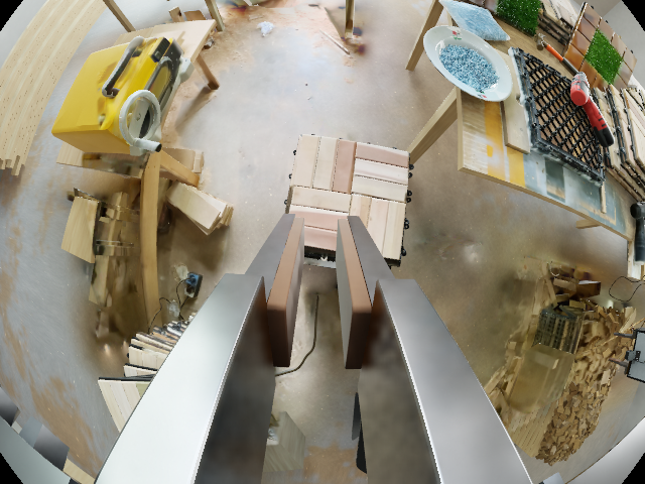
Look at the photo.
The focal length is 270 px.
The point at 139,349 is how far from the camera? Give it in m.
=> 0.53
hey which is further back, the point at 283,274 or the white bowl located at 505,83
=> white bowl located at 505,83
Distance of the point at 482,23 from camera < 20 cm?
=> No.
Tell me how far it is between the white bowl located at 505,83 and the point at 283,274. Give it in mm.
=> 635
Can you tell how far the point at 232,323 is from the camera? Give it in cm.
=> 3
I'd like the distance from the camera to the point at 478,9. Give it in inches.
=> 17
